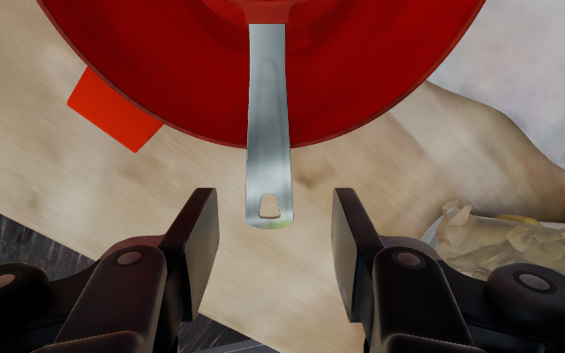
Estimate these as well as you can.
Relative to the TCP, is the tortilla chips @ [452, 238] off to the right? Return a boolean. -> true
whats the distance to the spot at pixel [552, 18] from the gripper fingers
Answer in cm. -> 19
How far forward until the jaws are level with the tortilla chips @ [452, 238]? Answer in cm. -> 9
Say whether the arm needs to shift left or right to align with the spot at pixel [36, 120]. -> left
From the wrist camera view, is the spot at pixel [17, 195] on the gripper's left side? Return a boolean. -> true
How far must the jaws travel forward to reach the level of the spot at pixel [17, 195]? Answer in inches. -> 4
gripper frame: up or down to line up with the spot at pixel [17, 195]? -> down
